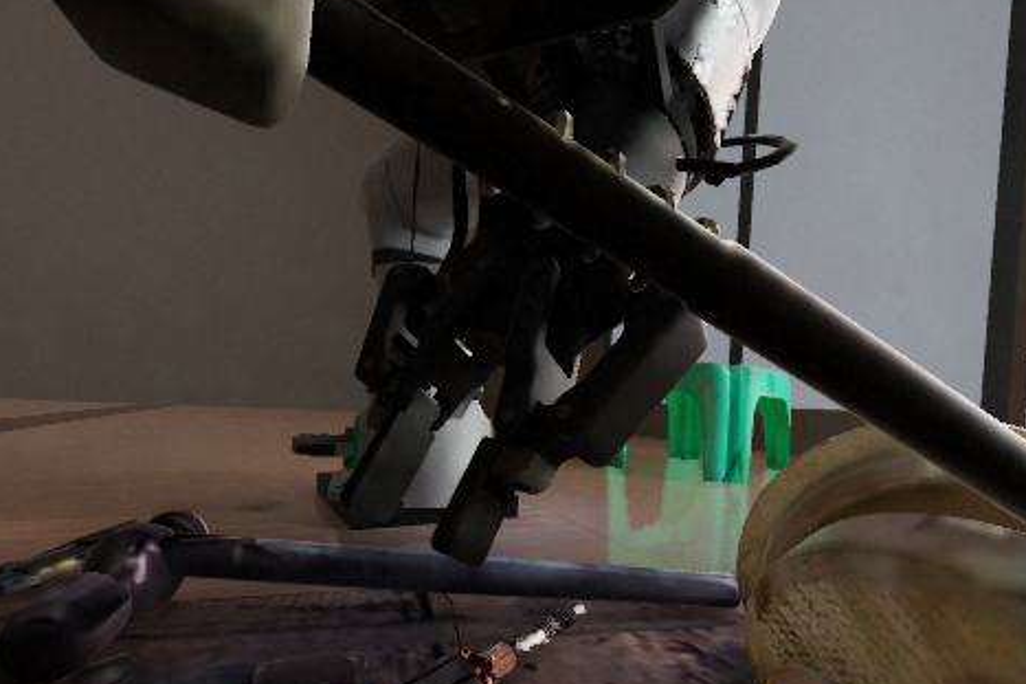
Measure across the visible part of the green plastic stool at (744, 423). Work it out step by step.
Physical size ≈ 28.6 cm
Opposite edges: (667, 423), (790, 423)
Size in pixels = 790 − 667 = 123 px
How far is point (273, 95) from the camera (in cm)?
4.1
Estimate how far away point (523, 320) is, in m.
0.169
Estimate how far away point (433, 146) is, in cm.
4.9
